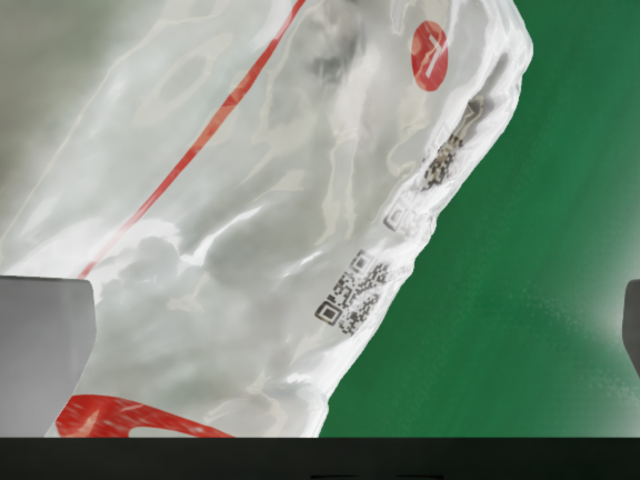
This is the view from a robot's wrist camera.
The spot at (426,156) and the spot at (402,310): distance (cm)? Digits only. 13.6
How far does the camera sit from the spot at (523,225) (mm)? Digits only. 439
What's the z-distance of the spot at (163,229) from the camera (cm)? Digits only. 25.3
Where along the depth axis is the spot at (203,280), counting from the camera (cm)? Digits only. 27.6
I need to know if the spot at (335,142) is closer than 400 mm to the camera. yes
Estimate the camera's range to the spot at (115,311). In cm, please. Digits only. 26.0
